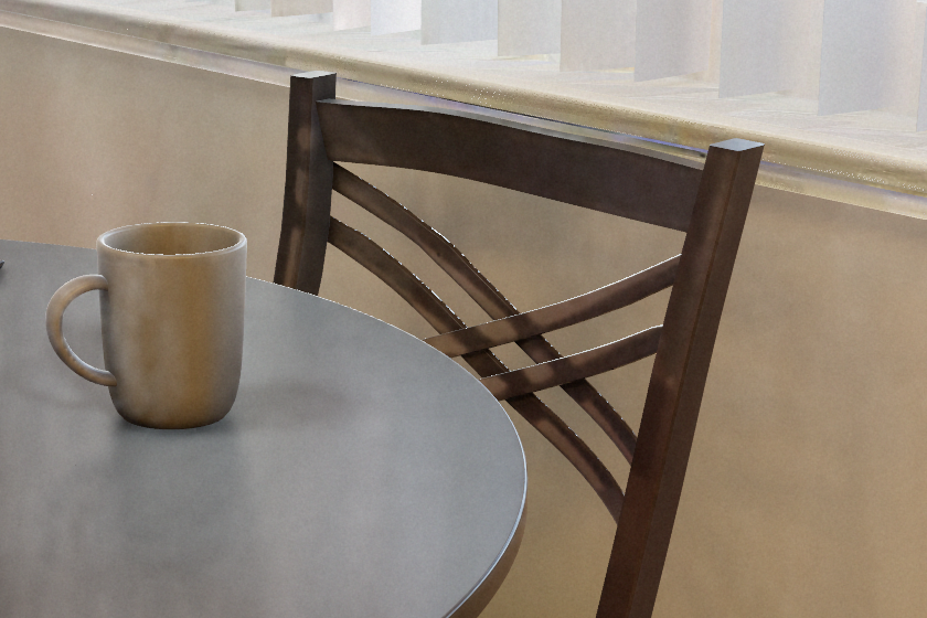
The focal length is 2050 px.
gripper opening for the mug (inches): 4.5
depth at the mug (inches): 45.9
